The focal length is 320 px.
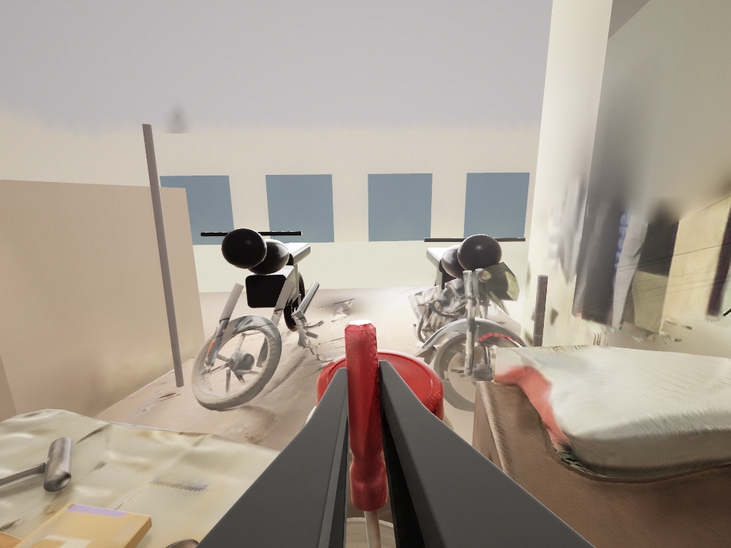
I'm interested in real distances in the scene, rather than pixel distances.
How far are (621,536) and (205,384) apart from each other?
1981 mm

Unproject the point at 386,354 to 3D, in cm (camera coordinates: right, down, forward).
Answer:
(2.3, 9.0, 36.0)

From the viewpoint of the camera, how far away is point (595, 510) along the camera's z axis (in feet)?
0.608

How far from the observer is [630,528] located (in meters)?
0.175

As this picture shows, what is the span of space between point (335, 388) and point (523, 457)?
0.202 m

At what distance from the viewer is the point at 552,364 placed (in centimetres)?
29.6

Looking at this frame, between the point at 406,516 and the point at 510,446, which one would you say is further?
the point at 510,446

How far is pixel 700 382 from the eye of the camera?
0.834 feet

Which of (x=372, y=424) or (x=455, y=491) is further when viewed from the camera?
(x=372, y=424)

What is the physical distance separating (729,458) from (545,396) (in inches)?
4.22

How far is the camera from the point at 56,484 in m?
0.434

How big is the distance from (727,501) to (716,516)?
18mm

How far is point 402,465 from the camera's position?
0.219 ft

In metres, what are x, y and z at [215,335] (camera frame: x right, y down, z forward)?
(-0.789, 0.322, 1.707)

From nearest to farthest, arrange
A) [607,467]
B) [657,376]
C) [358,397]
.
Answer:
[358,397], [607,467], [657,376]

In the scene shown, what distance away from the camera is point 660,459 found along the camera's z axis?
0.200m

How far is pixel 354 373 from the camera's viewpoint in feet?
0.350
